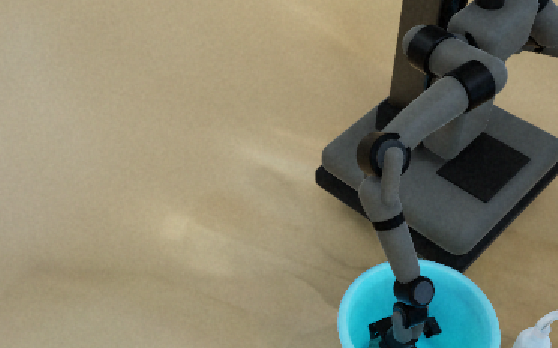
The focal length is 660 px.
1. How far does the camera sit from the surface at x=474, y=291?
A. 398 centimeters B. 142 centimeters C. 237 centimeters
B
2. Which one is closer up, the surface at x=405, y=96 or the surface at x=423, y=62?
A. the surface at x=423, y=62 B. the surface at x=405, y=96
A
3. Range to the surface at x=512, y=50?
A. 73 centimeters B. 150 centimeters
B
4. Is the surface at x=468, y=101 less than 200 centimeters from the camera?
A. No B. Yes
B
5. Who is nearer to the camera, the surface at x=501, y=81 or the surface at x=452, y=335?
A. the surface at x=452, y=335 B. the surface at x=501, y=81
B
